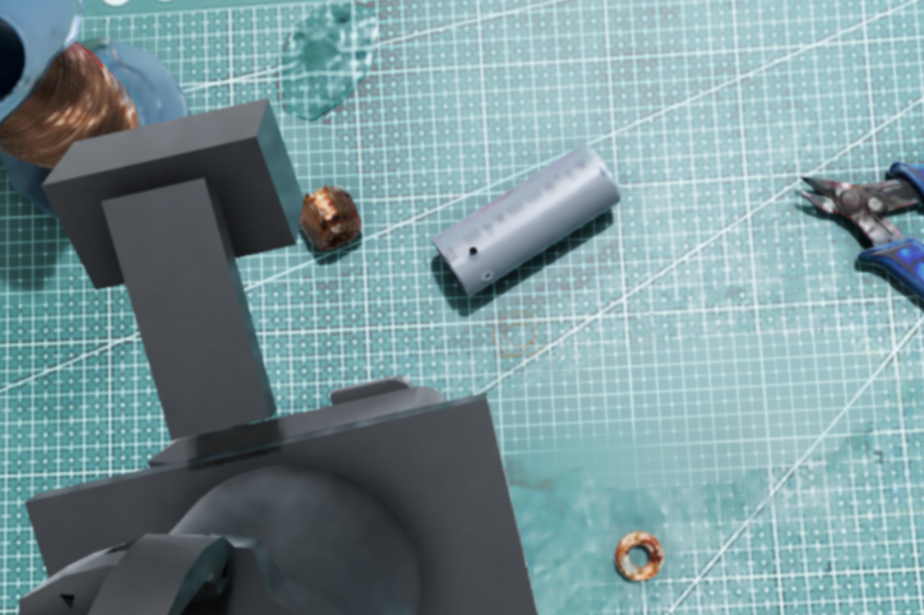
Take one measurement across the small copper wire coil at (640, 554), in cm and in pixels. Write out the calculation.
Real size: about 1.7 cm
Opposite edges: (640, 531), (640, 580)
Apparent size = 580 - 531 = 49 px
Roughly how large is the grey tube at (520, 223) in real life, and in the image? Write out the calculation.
Real size: about 6.7 cm
Opposite edges: (449, 268), (608, 168)
Apparent size = sqrt((608 - 449)^2 + (268 - 168)^2) = 188 px
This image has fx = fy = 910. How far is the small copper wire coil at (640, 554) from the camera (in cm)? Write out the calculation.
Distance from the camera = focal length * real size / apparent size = 910 * 1.7 / 49 = 31.6 cm
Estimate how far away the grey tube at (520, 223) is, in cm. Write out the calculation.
Distance from the camera = focal length * real size / apparent size = 910 * 6.7 / 188 = 32.4 cm
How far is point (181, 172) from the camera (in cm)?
17.4
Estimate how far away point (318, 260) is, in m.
0.351
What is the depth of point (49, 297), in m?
0.353
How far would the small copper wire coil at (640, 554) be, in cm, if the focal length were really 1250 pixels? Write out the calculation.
Distance from the camera = focal length * real size / apparent size = 1250 * 1.7 / 49 = 43.4 cm
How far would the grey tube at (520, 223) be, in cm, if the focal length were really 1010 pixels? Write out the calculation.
Distance from the camera = focal length * real size / apparent size = 1010 * 6.7 / 188 = 36.0 cm
